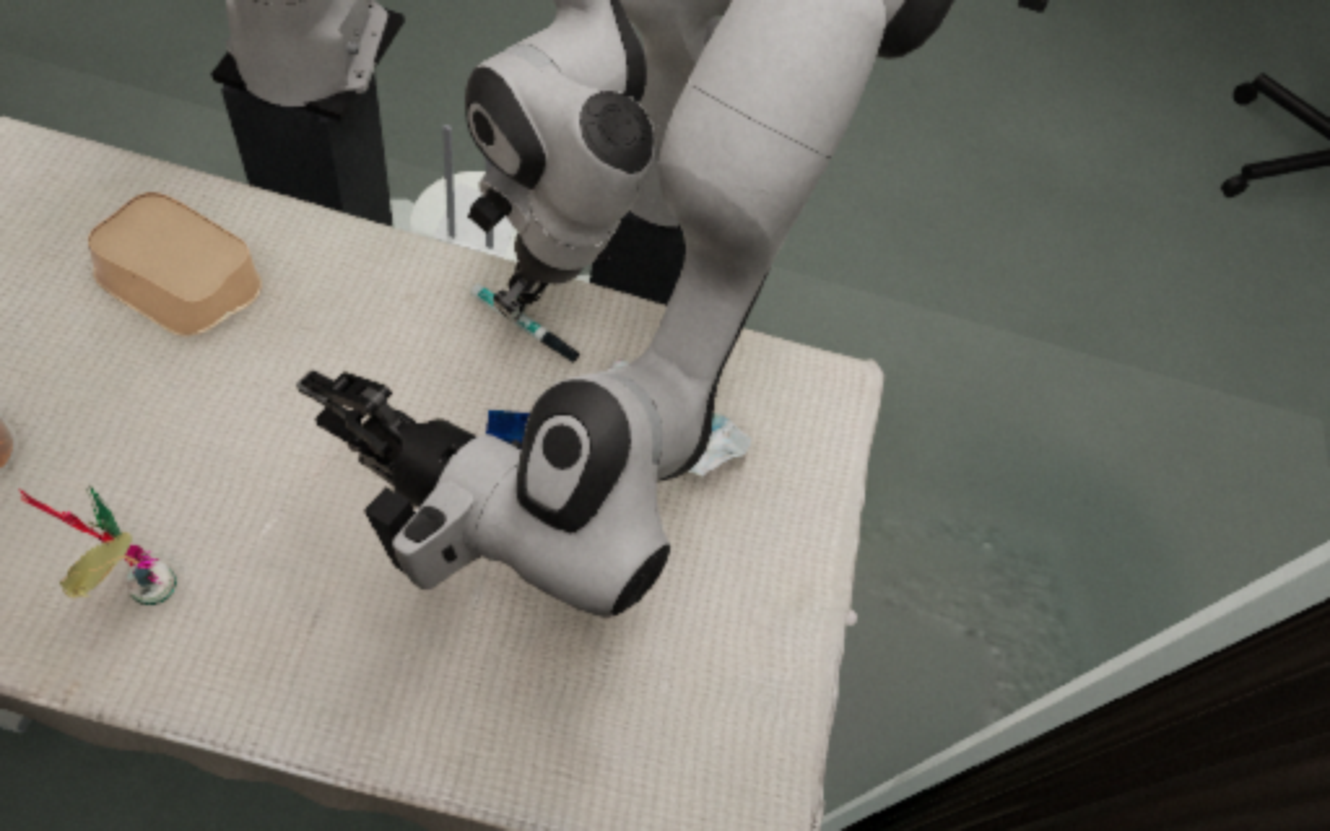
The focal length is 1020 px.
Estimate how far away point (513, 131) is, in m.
0.863
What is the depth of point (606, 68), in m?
0.906
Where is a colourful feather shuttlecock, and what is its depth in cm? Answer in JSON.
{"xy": [151, 575], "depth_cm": 94.4}
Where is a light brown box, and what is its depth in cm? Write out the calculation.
Position in the image: (157, 266)
Endpoints: (142, 314), (203, 215)
Size in the image = √((203 - 142)² + (314 - 215)²) = 116 px
True size ≈ 12.5 cm
Distance from the camera = focal length · true size / size in the image = 1020 · 12.5 / 116 = 109.9 cm
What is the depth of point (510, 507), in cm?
77.0
